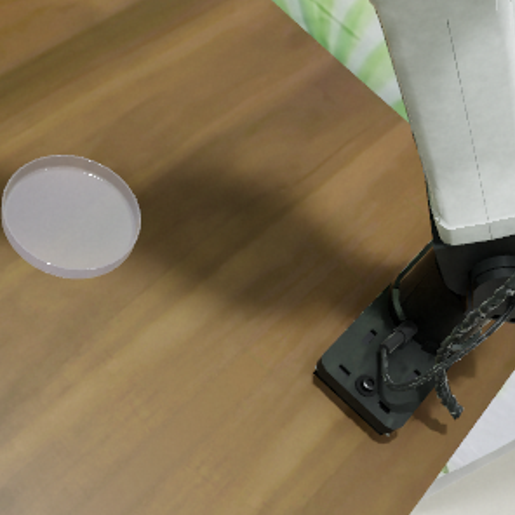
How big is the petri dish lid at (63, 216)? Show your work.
Physical size ≈ 9.2 cm
Endpoints: (1, 216), (140, 216)
Size in pixels = 140 - 1 = 139 px
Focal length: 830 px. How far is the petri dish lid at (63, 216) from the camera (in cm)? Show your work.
Depth = focal length * physical size / size in pixels = 830 * 9.2 / 139 = 54.9 cm
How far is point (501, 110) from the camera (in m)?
0.378
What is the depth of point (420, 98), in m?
0.372
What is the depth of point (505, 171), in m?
0.414
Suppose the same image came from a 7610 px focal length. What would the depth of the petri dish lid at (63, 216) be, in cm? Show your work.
Depth = focal length * physical size / size in pixels = 7610 * 9.2 / 139 = 503.7 cm
